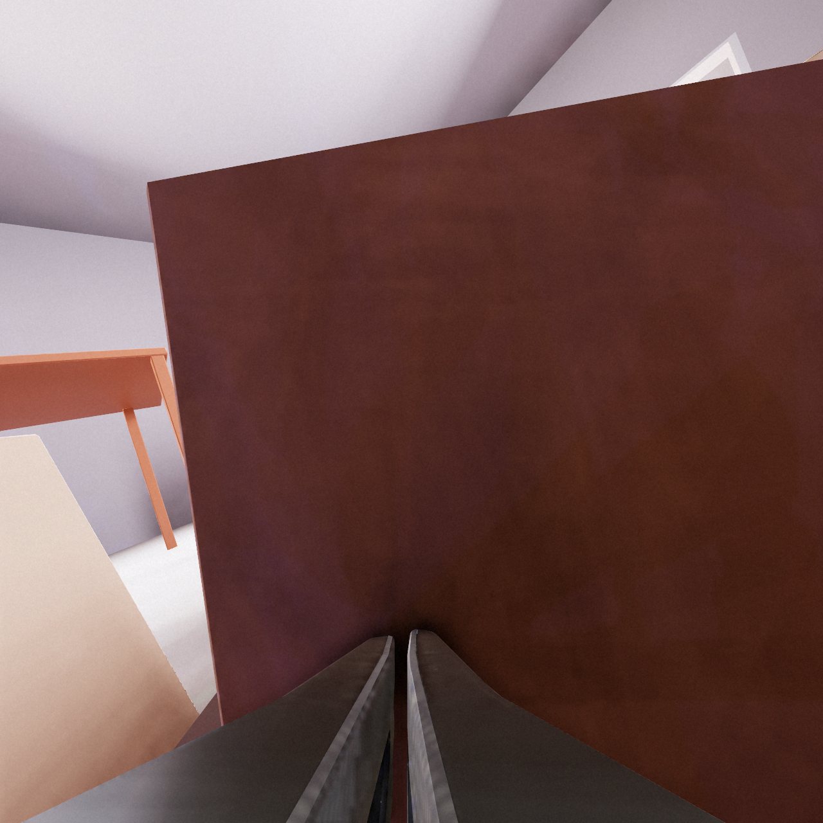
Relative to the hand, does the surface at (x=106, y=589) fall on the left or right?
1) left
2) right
1

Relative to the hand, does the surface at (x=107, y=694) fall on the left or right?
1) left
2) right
1

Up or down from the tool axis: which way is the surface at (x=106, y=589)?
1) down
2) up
1

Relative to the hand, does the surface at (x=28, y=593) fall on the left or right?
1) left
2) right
1

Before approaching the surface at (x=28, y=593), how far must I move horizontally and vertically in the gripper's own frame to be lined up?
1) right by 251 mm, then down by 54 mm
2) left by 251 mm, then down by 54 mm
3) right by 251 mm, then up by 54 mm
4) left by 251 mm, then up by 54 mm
2

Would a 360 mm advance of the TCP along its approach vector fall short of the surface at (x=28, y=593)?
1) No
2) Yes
1

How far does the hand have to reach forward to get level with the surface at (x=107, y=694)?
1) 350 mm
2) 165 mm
2

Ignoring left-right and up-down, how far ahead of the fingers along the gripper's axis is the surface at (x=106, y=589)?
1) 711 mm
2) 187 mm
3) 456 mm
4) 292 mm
2

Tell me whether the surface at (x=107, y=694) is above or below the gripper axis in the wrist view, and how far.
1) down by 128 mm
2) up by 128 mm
1

